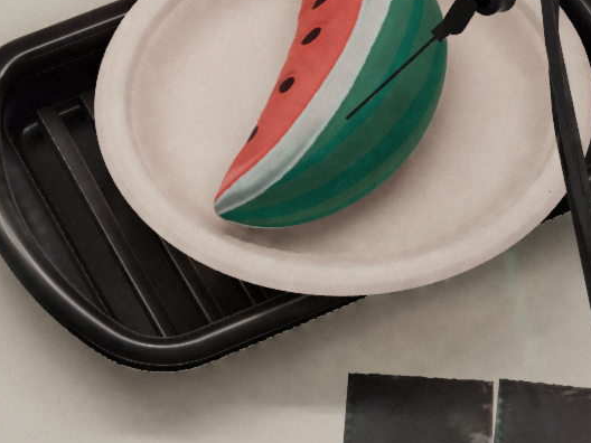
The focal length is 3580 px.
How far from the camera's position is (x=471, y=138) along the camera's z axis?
1263 millimetres

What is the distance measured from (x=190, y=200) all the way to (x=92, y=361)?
66 mm

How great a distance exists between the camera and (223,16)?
1.300 meters

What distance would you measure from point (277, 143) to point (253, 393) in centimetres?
8.9

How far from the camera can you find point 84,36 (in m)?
1.289

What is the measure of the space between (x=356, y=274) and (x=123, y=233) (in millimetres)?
103

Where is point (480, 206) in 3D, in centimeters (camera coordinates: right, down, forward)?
(6.4, -0.5, 124.2)

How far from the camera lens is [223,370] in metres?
1.242

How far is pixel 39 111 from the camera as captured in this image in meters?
1.299

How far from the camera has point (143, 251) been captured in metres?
1.267

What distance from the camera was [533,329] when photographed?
1.254m

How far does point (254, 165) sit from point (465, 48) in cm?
11.3

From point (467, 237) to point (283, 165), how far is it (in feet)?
0.221

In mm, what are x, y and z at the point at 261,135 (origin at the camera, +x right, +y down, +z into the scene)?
(-12, -29, 1223)

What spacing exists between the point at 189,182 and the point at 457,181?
94 mm

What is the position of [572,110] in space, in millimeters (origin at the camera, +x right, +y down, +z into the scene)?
(76, -31, 980)

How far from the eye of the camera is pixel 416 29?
1236 millimetres

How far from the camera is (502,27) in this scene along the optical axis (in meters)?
1.290
